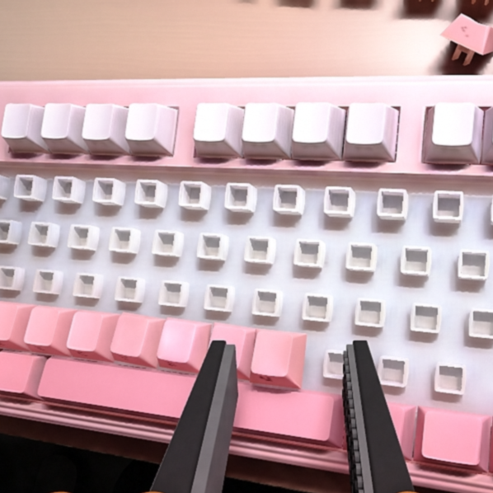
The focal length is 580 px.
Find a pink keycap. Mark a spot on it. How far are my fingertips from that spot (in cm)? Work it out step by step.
Where the fingertips would meet: at (289, 370), depth ≈ 18.7 cm
Pink keycap: at (486, 35), depth ≈ 21.6 cm
Ahead = object depth − fingertip depth = 21.6 − 18.7 = 2.9 cm
Right of the fingertips ≈ 7.2 cm
Down from the fingertips ≈ -11.8 cm
Straight-line distance = √(ahead² + right² + down²) = √(2.9² + 7.2² + (-11.8)²) = 14.1 cm
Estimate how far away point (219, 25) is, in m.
0.265
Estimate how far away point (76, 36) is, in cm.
28.5
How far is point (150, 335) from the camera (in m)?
0.213
